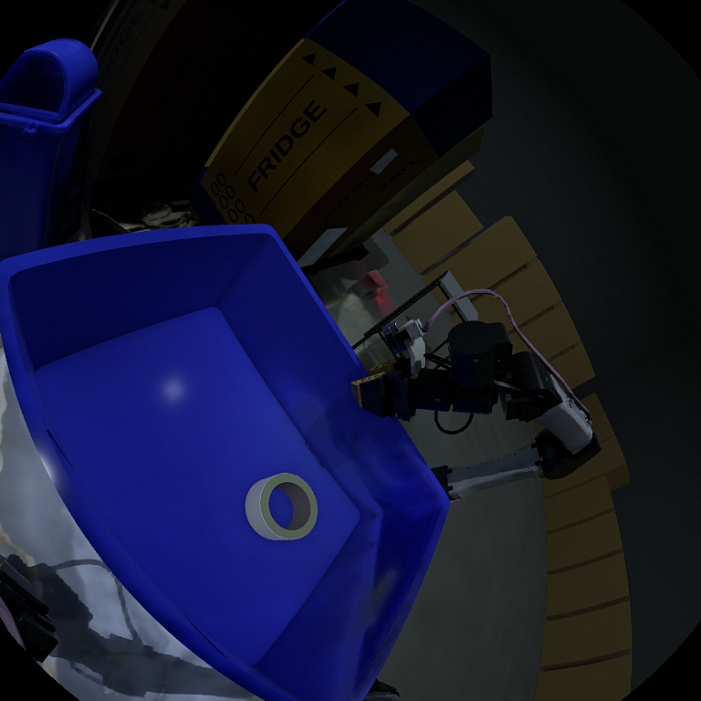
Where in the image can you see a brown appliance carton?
(299, 169)

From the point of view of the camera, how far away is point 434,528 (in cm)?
39.0

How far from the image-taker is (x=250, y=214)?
121.7cm

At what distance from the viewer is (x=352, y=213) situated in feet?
4.63

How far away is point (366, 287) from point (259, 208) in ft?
4.03

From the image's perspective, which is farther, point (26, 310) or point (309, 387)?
point (309, 387)

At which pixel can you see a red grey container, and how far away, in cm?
(369, 281), 226.4 cm

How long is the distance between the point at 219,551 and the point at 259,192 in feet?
4.23

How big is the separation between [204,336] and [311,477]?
0.32m

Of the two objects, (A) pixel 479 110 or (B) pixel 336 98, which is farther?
(A) pixel 479 110

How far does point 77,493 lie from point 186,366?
0.34 m

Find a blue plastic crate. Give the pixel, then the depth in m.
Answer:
[213,385], 0.472 m

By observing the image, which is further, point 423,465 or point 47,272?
point 423,465

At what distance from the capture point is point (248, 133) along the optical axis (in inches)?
41.98

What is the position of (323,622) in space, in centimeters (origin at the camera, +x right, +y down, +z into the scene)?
(-3.7, 37.9, 30.4)

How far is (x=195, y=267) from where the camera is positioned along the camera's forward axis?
385 millimetres

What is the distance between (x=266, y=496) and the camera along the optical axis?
1.285 feet

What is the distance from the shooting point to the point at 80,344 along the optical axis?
30.9 centimetres

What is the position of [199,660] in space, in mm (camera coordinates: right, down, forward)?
(-204, 419, 220)

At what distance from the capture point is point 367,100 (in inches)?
33.47
